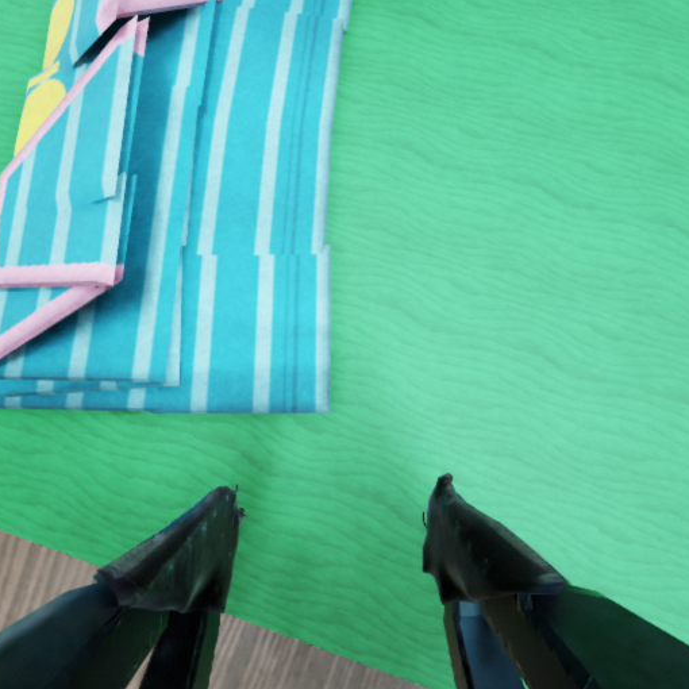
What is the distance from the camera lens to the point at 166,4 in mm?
179

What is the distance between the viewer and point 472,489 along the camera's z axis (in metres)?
0.175

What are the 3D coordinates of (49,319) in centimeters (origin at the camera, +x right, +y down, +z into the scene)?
(-11.1, -1.0, 15.5)

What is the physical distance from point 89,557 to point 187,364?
0.272 ft

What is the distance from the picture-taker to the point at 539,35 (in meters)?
0.218

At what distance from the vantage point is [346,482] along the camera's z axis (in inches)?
6.89

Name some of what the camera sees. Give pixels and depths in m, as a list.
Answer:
- striped garment (195, 79): 0.196 m

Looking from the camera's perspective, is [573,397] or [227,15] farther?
[227,15]

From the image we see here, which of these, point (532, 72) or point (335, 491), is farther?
point (532, 72)

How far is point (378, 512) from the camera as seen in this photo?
0.173m

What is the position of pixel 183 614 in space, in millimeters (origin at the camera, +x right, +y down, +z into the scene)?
(-28, 47, 76)

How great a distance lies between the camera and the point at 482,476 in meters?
0.176

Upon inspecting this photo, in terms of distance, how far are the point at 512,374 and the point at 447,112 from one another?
0.134m

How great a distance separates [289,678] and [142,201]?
24.8 centimetres

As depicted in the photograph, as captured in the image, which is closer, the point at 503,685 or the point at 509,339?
the point at 503,685

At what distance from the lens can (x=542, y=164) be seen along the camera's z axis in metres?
0.203

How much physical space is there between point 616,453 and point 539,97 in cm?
17.4

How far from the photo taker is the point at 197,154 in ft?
0.645
